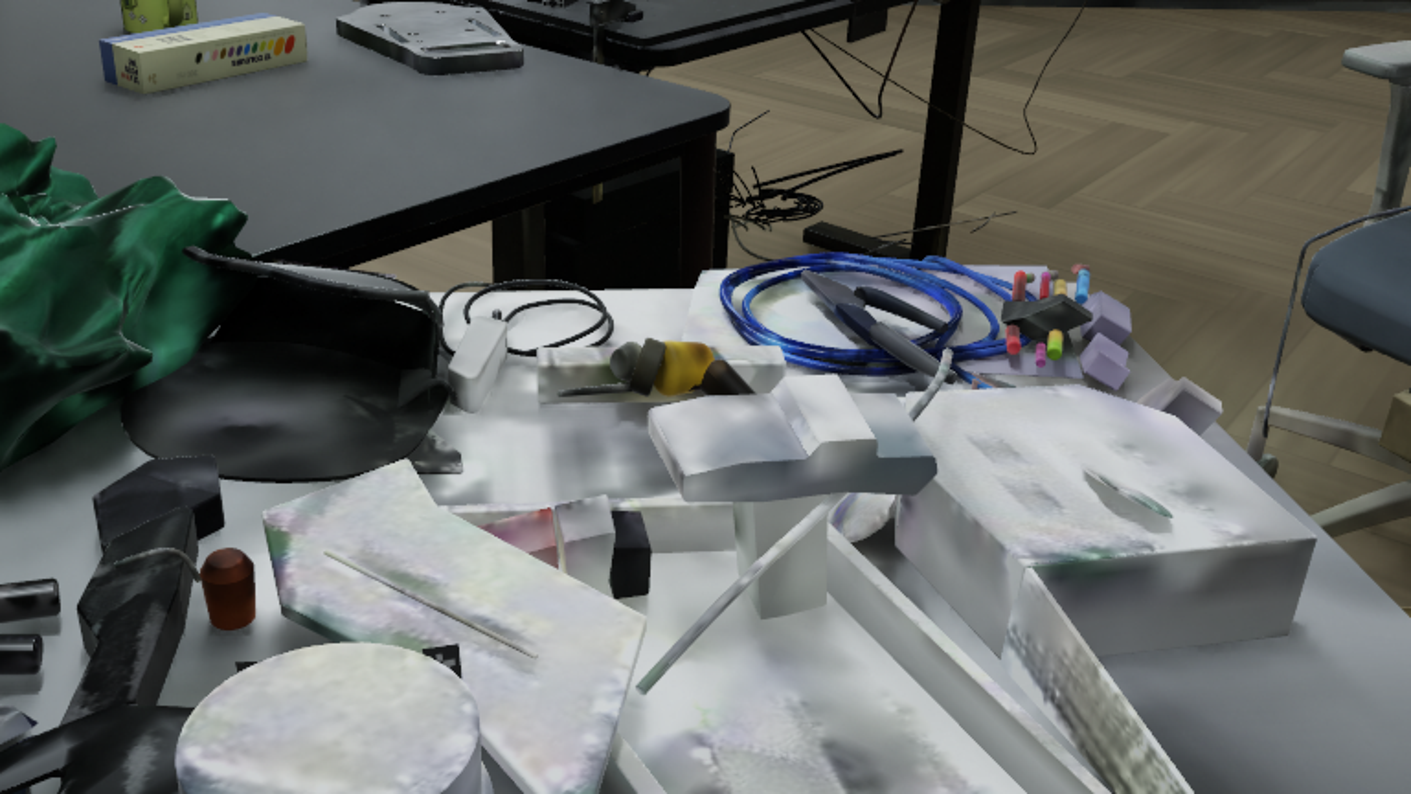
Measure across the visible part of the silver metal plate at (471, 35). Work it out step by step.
Physical span ~ 21.0 cm
Opposite edges: (341, 38), (510, 38)
Apparent span = 510 - 341 = 169 px
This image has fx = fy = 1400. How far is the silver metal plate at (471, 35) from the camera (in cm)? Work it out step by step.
Distance from the camera = focal length * physical span / apparent span = 1400 * 21.0 / 169 = 174.0 cm
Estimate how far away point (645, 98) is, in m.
1.509
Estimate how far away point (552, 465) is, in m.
0.853
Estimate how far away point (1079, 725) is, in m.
0.642
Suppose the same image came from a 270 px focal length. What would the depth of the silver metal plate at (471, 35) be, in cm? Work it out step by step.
Distance from the camera = focal length * physical span / apparent span = 270 * 21.0 / 169 = 33.6 cm
